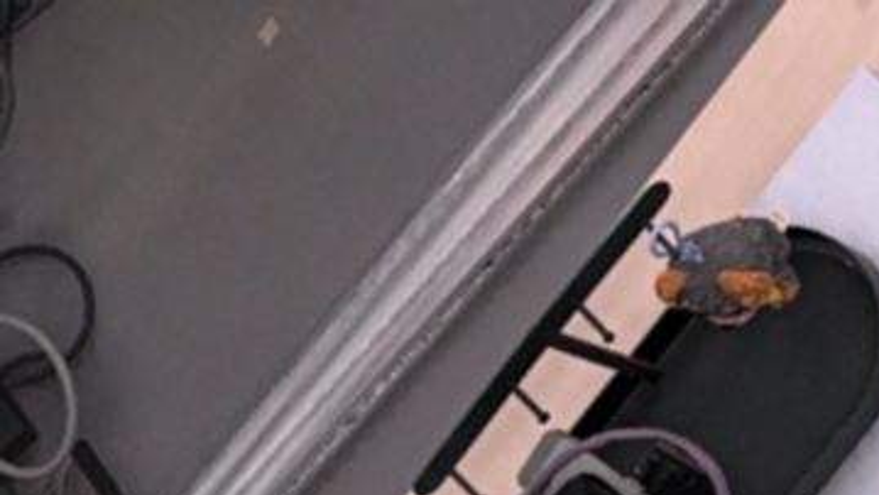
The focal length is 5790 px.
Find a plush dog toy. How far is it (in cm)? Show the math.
Pixel: (745, 263)
Edges: (712, 224), (745, 320)
Apparent span = sqrt((745 - 712)^2 + (320 - 224)^2) = 102 px
Physical span ≈ 6.5 cm
Distance = focal length * physical span / apparent span = 5790 * 6.5 / 102 = 369.0 cm
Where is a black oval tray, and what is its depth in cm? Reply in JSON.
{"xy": [755, 393], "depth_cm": 367.8}
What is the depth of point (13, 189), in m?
4.782
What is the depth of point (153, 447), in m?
4.673
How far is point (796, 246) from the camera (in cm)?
368.3
